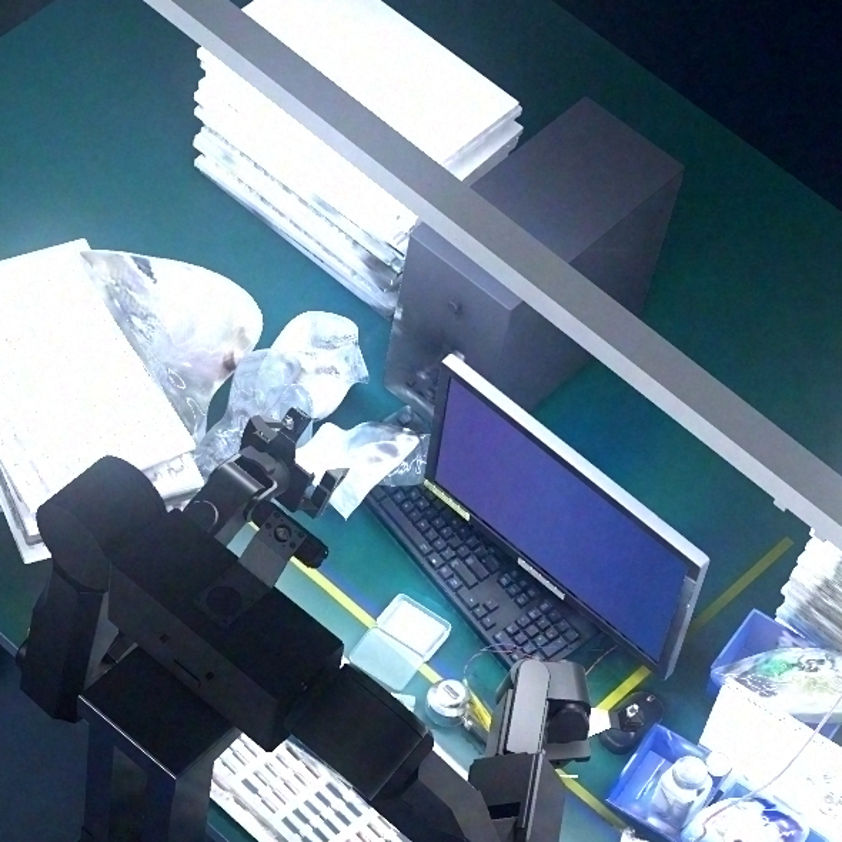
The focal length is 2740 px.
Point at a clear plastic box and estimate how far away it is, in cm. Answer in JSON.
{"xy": [400, 658], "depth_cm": 373.3}
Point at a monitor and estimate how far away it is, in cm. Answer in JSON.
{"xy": [474, 461], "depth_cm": 366.8}
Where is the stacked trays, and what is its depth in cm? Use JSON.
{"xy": [93, 403], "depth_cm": 377.9}
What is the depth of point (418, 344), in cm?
386.0
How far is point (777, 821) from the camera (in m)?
3.544
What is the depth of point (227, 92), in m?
3.975
